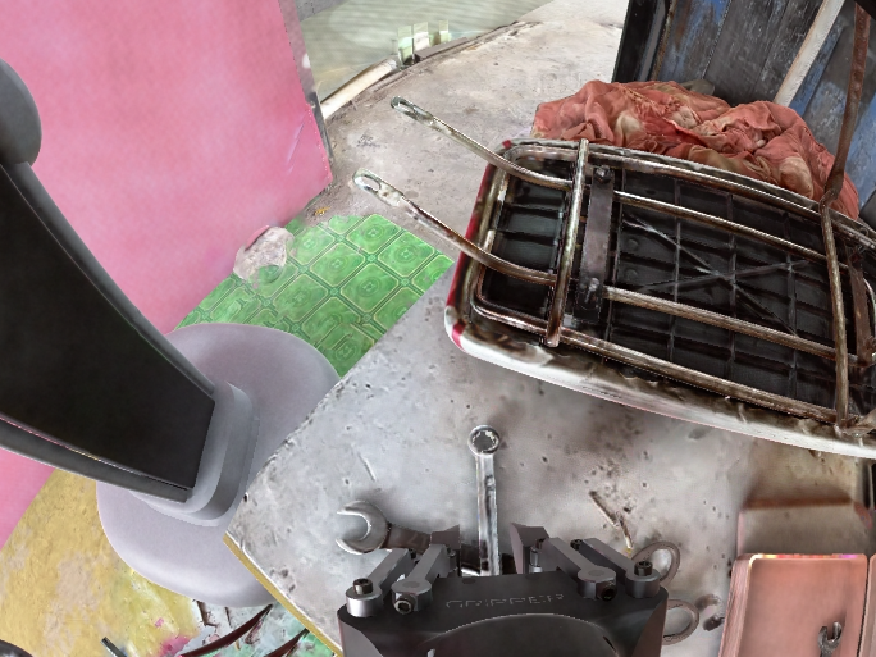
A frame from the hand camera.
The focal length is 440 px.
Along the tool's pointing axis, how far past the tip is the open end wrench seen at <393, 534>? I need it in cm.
0.5 cm
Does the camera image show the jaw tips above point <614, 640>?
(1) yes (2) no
(1) yes
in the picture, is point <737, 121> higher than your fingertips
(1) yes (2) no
(1) yes
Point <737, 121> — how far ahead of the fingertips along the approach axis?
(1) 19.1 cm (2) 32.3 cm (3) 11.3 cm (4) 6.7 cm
(4) 6.7 cm
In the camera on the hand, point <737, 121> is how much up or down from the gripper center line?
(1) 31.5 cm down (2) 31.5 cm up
(2) 31.5 cm up
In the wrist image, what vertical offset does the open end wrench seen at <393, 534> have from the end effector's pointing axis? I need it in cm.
0.7 cm down
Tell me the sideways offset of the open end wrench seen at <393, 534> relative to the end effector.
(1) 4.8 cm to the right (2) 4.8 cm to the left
(2) 4.8 cm to the left
